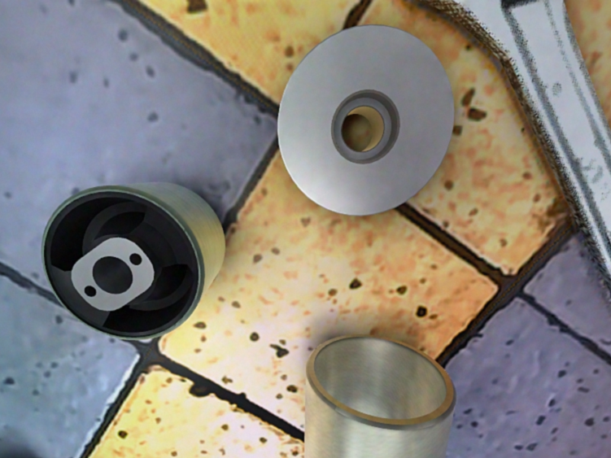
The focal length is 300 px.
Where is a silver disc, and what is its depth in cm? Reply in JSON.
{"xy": [365, 62], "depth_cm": 11.9}
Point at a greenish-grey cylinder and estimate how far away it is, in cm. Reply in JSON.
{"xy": [114, 263], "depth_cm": 12.0}
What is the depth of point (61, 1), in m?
0.13
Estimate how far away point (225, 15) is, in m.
0.13
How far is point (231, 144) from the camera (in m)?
0.15
